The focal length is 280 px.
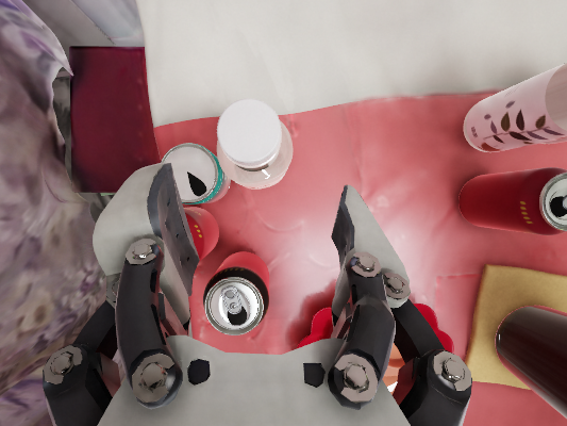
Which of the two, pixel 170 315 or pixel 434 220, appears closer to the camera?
pixel 170 315

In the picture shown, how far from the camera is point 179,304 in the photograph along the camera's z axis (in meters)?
0.095

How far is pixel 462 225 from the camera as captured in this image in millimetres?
393

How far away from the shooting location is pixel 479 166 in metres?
0.391

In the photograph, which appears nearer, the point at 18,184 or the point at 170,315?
the point at 170,315

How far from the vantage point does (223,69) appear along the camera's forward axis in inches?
14.46

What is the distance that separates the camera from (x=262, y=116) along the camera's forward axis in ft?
0.570

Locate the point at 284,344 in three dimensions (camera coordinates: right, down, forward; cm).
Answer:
(0.0, 18.1, 38.9)

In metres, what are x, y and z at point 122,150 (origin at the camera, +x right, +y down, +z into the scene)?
(-0.350, -0.135, 0.587)

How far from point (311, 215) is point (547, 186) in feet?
0.764

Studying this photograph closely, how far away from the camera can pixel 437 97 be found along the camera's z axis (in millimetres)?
383

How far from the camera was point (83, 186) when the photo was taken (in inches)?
23.09

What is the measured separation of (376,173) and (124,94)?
54.2 cm

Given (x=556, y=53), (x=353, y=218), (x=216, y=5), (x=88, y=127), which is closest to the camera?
(x=353, y=218)

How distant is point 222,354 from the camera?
0.066 meters

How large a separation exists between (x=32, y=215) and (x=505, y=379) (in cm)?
71.9

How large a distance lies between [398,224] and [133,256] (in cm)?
36.9
